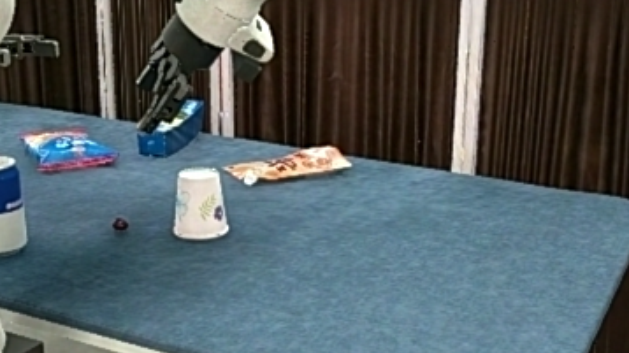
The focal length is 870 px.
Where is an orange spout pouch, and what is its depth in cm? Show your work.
Location: (308, 165)
Edges: (225, 169), (344, 159)
Span in pixels = sqrt((344 - 225)^2 + (169 - 159)^2) = 119 px
Actual span ≈ 19.9 cm
Depth = focal length * actual span / span in pixels = 870 * 19.9 / 119 = 145.5 cm
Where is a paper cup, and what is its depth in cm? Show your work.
Location: (195, 213)
Edges: (201, 169), (201, 238)
Span in pixels = 238 - 169 = 69 px
Actual span ≈ 9.6 cm
Depth = focal length * actual span / span in pixels = 870 * 9.6 / 69 = 121.0 cm
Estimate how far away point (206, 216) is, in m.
1.152
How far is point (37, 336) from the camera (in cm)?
242.1
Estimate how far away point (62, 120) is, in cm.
178.0
